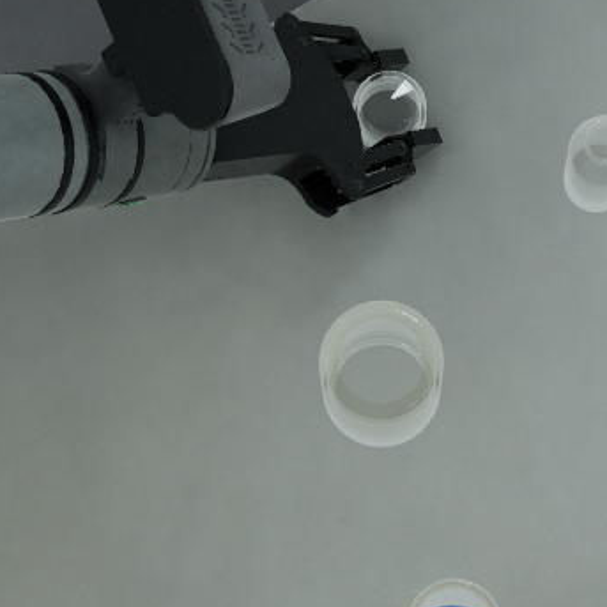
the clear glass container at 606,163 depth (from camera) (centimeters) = 105.1
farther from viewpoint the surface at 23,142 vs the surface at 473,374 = surface at 473,374
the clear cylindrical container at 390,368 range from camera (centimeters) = 102.3
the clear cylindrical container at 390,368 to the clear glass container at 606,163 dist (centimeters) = 13.4
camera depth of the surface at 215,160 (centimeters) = 99.9
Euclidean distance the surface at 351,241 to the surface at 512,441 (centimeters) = 11.9
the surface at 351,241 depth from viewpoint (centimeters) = 112.0
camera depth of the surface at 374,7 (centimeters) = 114.0
